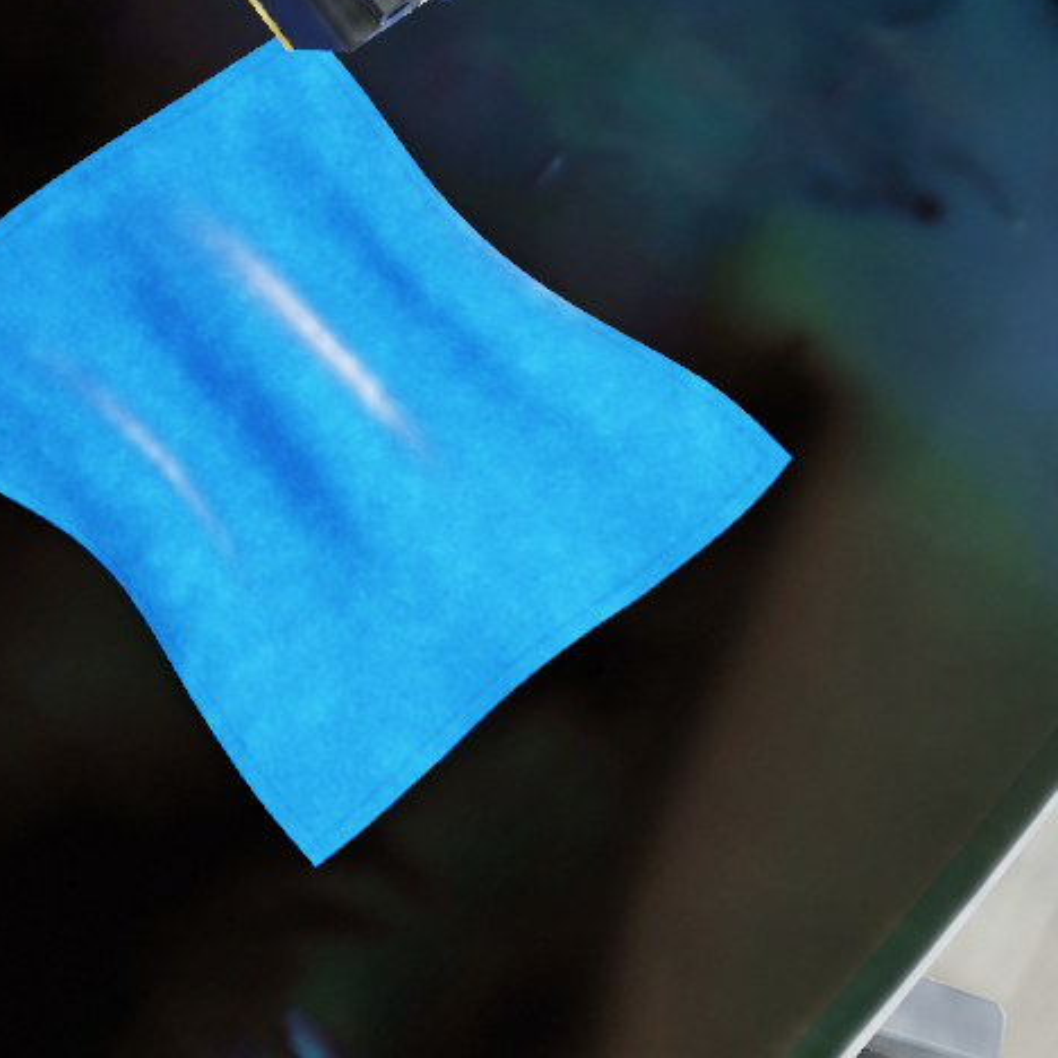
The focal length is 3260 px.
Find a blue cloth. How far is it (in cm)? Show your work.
Location: (353, 530)
Opposite edges: (131, 597), (490, 245)
Size in pixels = √((490 - 131)² + (597 - 245)²) = 503 px
Real size ≈ 14.1 cm
Distance = focal length × real size / size in pixels = 3260 × 14.1 / 503 = 91.4 cm
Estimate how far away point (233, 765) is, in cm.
84.0
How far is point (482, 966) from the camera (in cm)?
81.6
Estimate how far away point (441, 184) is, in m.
0.912
